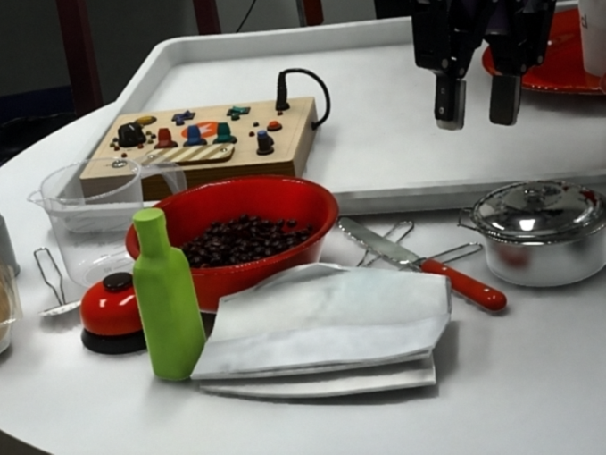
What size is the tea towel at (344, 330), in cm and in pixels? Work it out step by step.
Physical size ≈ 16.4 cm
Edges: (212, 330), (444, 330)
Apparent size = 444 - 212 = 232 px
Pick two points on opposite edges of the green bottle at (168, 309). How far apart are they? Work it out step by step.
Physical size ≈ 12.2 cm
Edges: (146, 208), (184, 378)
Apparent size = sqrt((184 - 146)^2 + (378 - 208)^2) = 174 px
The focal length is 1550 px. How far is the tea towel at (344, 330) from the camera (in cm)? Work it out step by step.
Distance = focal length * physical size / apparent size = 1550 * 16.4 / 232 = 109.6 cm
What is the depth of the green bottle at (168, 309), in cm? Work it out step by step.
Distance = focal length * physical size / apparent size = 1550 * 12.2 / 174 = 108.7 cm
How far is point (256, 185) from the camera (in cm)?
124.1
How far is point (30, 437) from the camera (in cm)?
104.5
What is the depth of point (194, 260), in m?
1.199
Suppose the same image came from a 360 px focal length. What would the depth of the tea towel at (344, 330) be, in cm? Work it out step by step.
Distance = focal length * physical size / apparent size = 360 * 16.4 / 232 = 25.4 cm
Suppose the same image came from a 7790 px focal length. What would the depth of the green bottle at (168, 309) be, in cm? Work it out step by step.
Distance = focal length * physical size / apparent size = 7790 * 12.2 / 174 = 546.2 cm
